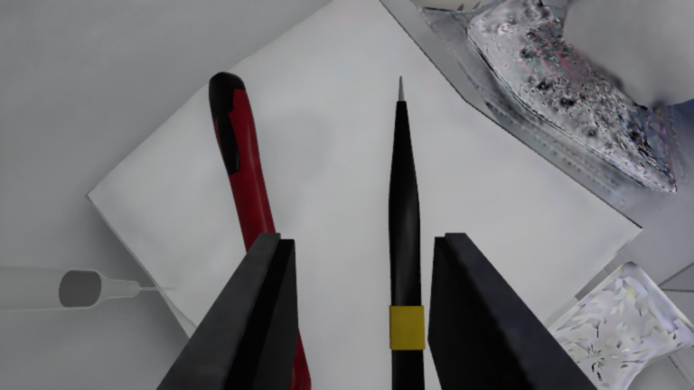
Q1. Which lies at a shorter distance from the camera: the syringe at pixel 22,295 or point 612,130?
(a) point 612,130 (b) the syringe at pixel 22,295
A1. b

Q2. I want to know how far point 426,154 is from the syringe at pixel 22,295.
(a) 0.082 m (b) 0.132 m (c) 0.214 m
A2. b

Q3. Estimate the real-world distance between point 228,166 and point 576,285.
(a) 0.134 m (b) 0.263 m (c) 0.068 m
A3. a

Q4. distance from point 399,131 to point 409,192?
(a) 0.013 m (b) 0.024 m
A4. b

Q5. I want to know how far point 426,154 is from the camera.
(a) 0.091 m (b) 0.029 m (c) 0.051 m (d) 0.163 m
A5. d

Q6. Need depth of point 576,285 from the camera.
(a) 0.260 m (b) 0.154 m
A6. b

